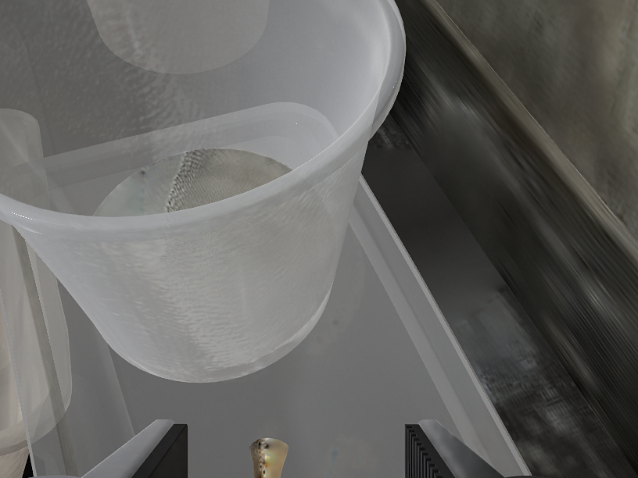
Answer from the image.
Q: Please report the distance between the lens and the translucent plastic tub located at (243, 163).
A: 28.1 centimetres
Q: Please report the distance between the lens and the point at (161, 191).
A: 27.4 centimetres
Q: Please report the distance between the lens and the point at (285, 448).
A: 22.8 centimetres
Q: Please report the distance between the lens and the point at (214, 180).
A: 27.7 centimetres
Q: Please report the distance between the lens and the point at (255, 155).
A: 28.1 centimetres
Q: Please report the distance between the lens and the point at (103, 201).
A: 26.8 centimetres
